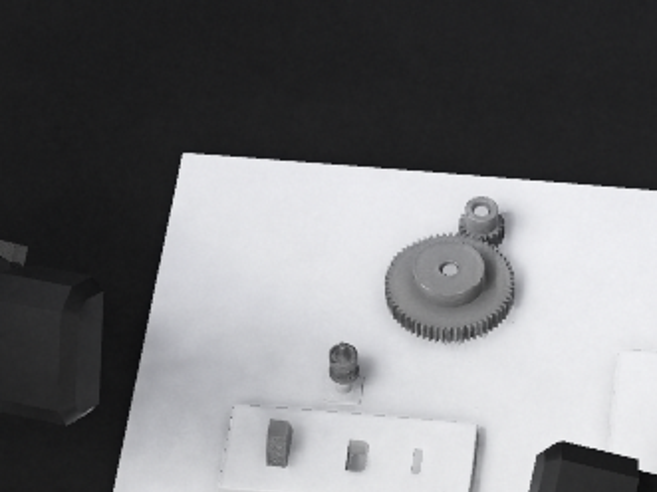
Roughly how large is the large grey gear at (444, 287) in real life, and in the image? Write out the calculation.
Real span ≈ 6.2 cm
Edge pixels: (385, 287), (514, 287)
Apparent span = 514 - 385 = 129 px
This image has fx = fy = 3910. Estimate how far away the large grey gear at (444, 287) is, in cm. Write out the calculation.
Depth = focal length * real span / apparent span = 3910 * 6.2 / 129 = 187.9 cm
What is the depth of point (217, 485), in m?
1.833
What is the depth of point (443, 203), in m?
1.941
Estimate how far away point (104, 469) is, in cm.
184.5
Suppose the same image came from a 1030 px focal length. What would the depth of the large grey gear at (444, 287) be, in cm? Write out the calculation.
Depth = focal length * real span / apparent span = 1030 * 6.2 / 129 = 49.5 cm
